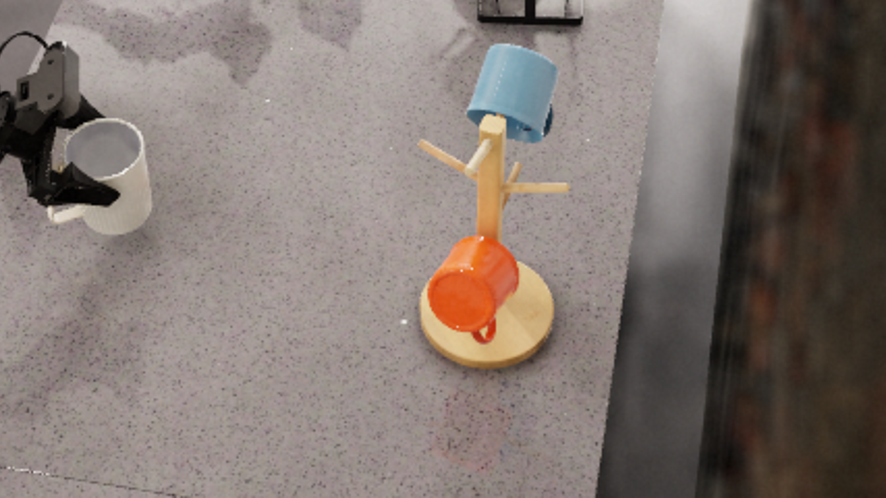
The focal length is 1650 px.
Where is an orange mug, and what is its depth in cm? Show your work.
Location: (467, 306)
Endpoints: (451, 329), (496, 241)
Apparent size = √((496 − 451)² + (329 − 241)²) = 99 px
Actual size ≈ 9.3 cm
Depth = focal length × actual size / apparent size = 1650 × 9.3 / 99 = 155.0 cm
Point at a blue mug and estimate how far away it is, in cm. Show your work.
Location: (532, 73)
Endpoints: (477, 79), (551, 105)
Apparent size = √((551 − 477)² + (105 − 79)²) = 78 px
Actual size ≈ 7.1 cm
Depth = focal length × actual size / apparent size = 1650 × 7.1 / 78 = 150.2 cm
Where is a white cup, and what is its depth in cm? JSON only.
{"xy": [100, 142], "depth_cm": 170.4}
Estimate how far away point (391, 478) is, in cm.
153.7
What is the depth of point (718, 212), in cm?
281.0
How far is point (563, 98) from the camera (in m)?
1.865
